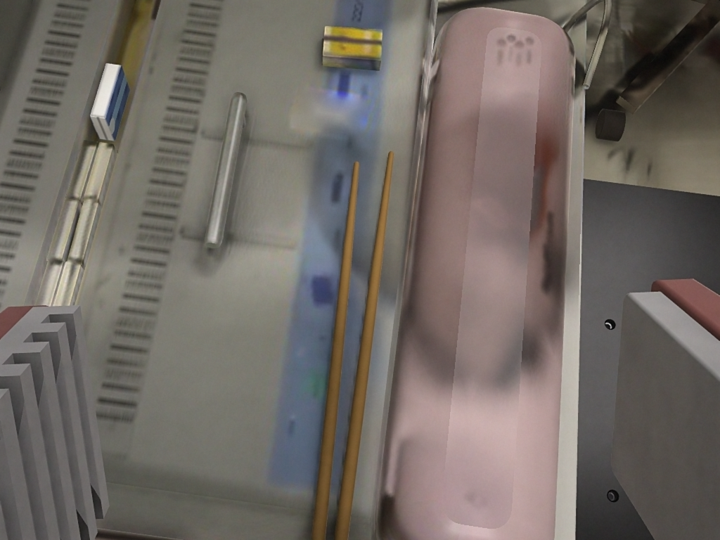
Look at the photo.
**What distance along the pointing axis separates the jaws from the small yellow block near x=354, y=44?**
I'd say 42.7 centimetres.

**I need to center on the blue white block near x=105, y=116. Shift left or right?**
Looks like left.

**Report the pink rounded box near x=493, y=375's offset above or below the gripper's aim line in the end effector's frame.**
The up/down offset of the pink rounded box near x=493, y=375 from the tool axis, in the gripper's own frame, is 14.0 centimetres down.

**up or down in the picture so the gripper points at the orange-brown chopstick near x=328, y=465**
Go down to aim at the orange-brown chopstick near x=328, y=465.

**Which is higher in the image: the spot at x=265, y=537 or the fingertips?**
In the image, the fingertips appear higher than the spot at x=265, y=537.

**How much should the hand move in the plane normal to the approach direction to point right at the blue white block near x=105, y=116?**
The in-plane displacement from the gripper axis to the blue white block near x=105, y=116 amounts to 13.2 centimetres to the left and 2.3 centimetres down.

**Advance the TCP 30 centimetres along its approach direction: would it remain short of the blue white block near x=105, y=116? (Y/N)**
Y

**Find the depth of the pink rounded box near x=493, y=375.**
The depth is 40.1 centimetres.

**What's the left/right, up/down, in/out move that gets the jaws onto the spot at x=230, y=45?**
Head 6.2 centimetres to the left, 1.5 centimetres up and 43.5 centimetres forward.

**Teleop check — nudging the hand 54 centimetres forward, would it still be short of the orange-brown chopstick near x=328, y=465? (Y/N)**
N

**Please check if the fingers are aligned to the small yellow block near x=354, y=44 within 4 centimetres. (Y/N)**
Y

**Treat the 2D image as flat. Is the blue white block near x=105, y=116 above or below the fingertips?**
The blue white block near x=105, y=116 appears above the fingertips in the 2D image.

